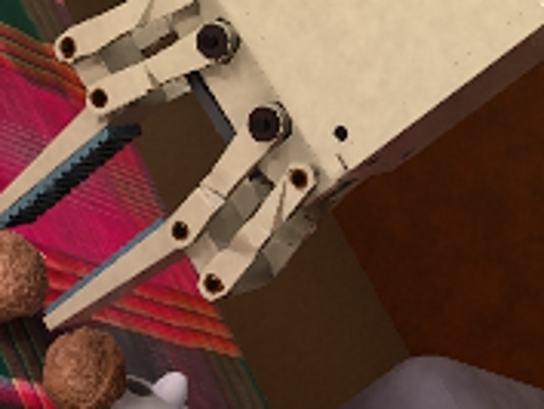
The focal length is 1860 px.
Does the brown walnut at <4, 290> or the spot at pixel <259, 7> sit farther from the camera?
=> brown walnut at <4, 290>
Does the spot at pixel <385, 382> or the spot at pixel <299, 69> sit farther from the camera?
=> spot at pixel <385, 382>
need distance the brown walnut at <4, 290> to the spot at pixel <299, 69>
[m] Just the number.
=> 0.157
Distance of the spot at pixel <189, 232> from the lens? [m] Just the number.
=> 0.544
